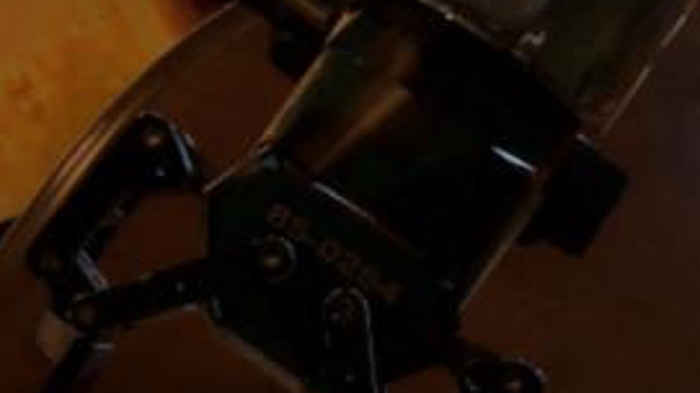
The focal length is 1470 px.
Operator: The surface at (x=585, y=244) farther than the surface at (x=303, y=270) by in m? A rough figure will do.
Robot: 0.08
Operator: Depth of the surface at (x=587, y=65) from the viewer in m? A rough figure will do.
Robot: 0.39
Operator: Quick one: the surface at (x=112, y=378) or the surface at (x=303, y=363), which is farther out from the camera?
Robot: surface at (x=112, y=378)
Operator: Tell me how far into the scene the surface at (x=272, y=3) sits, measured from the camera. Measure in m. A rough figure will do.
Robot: 0.51
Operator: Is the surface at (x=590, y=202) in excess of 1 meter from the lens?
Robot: nope
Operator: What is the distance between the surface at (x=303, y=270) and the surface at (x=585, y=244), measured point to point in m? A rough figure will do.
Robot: 0.12
